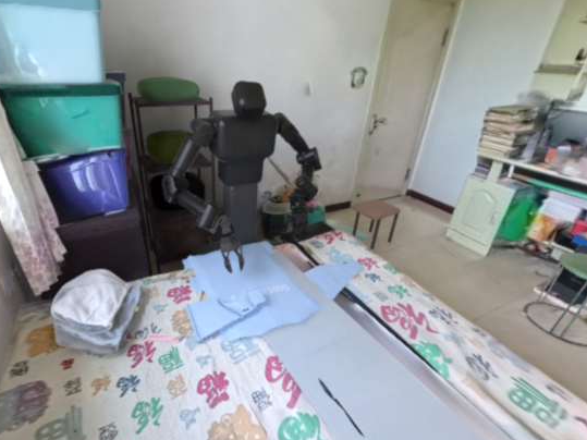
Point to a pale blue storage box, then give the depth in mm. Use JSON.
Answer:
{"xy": [47, 49], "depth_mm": 978}

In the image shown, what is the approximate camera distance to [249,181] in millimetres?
1668

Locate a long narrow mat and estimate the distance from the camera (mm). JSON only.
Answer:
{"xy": [400, 350], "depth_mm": 1289}

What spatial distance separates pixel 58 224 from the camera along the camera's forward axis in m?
1.20

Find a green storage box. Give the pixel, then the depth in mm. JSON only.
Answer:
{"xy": [76, 115], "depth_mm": 1107}

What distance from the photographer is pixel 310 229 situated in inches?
93.74

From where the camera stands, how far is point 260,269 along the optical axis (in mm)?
1601

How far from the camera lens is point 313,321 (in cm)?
134.2

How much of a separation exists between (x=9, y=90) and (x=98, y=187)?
470mm

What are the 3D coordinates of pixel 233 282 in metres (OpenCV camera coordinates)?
(-0.301, 0.307, 1.481)

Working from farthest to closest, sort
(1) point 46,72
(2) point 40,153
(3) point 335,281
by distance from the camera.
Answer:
(3) point 335,281, (2) point 40,153, (1) point 46,72

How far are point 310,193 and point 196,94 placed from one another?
924 mm

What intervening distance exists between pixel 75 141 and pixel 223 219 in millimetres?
697

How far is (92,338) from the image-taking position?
1.03 meters

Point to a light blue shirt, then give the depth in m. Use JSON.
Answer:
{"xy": [260, 304], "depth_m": 1.372}

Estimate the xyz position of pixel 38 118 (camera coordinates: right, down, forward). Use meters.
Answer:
(-0.976, -0.390, 1.035)

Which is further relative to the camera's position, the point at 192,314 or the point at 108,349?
the point at 192,314

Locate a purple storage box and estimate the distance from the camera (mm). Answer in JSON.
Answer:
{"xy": [66, 179], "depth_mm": 1171}

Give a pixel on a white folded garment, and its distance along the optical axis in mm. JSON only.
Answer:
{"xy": [96, 297], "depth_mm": 1148}

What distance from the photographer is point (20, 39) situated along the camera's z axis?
3.025 ft

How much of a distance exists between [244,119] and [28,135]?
35.34 inches

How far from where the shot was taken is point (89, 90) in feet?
3.59

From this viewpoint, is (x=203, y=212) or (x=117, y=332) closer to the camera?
(x=117, y=332)
